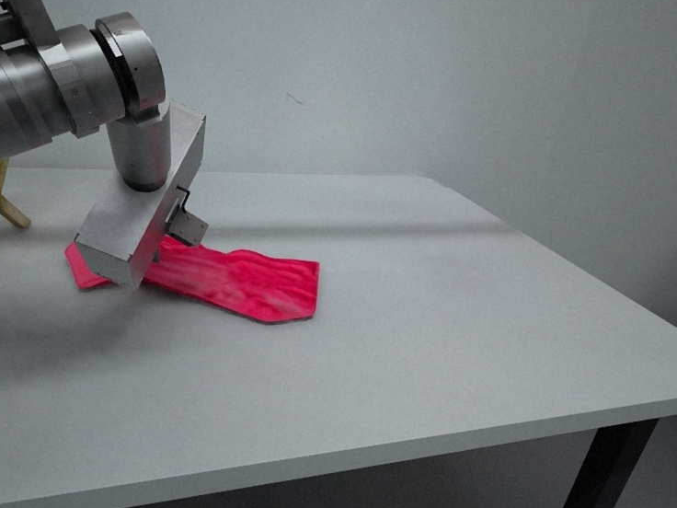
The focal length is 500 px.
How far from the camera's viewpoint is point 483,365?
513mm

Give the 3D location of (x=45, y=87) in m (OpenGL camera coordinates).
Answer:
(-0.148, 0.083, -0.251)

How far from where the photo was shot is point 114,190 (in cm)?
39.8

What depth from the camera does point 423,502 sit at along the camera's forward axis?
122.5 centimetres

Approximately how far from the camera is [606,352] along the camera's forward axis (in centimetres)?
56.5

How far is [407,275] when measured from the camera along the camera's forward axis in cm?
69.4

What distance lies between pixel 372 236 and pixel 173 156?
44.6cm

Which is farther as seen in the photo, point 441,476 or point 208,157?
point 441,476

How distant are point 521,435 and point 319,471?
19.1cm

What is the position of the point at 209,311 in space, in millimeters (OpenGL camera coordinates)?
(-145, -65, -551)

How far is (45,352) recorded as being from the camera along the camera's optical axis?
455 mm

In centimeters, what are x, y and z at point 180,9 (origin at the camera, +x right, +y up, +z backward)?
(-29.2, 45.0, -93.2)

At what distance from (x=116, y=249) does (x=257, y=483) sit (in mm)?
211

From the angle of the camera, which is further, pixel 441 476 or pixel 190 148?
pixel 441 476

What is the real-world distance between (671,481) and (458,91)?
122.9 cm

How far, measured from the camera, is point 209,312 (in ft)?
1.803

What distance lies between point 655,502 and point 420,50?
1.307m

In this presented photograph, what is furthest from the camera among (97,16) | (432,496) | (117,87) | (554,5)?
(432,496)

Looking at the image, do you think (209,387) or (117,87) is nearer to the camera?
(117,87)

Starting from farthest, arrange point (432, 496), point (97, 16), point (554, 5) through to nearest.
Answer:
point (432, 496) → point (554, 5) → point (97, 16)

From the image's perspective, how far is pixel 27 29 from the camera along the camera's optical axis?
242 millimetres

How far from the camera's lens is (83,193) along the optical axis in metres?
0.856

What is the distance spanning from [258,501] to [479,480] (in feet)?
1.924
